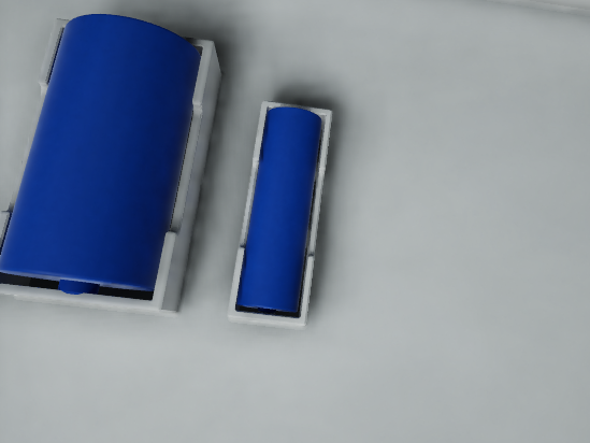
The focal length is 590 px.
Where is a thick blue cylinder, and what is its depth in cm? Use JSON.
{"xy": [125, 130], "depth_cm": 12.6}
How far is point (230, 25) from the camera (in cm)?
17.1
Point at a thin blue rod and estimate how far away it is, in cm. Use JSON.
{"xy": [285, 151], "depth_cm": 14.6}
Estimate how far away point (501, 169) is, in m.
0.166
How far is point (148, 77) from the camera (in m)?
0.131
